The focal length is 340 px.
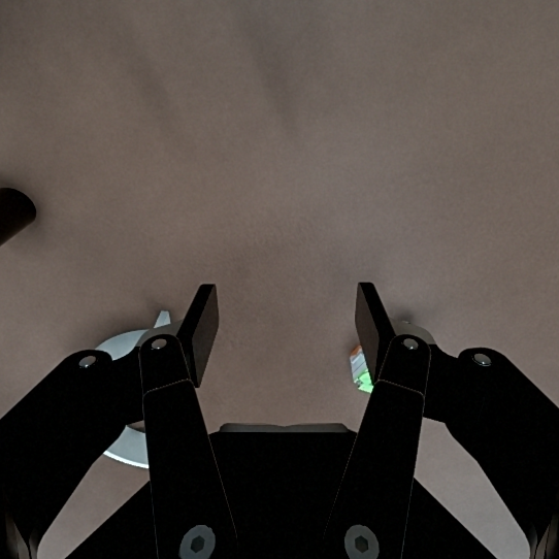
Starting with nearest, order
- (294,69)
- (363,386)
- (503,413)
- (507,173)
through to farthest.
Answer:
(503,413) → (294,69) → (507,173) → (363,386)

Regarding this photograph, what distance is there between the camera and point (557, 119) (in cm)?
18.5

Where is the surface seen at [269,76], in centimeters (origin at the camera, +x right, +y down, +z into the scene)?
(-0.5, -11.0, 17.3)

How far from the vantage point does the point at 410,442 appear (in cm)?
7.2

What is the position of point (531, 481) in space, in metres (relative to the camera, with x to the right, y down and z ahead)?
(0.060, 0.047, 0.085)

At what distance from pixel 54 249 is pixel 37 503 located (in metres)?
0.195

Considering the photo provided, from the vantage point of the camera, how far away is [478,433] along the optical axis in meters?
0.104

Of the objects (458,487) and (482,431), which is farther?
(458,487)

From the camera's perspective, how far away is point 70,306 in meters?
0.272

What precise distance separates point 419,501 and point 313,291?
0.196 m

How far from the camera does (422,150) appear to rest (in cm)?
19.6

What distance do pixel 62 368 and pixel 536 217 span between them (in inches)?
10.77

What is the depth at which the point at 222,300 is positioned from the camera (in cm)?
26.8

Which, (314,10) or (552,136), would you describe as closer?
(314,10)

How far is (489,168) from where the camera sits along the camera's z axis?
203 millimetres

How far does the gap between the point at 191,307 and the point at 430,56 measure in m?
0.174

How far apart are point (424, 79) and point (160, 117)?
0.148 m

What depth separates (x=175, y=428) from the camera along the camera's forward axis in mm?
76

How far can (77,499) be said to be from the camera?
45.8 cm

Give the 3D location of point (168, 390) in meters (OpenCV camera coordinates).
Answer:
(-0.026, 0.025, 0.085)

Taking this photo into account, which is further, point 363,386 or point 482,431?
point 363,386

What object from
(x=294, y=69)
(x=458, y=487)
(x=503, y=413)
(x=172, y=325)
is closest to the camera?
(x=503, y=413)

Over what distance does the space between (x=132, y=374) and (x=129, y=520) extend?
0.042 meters
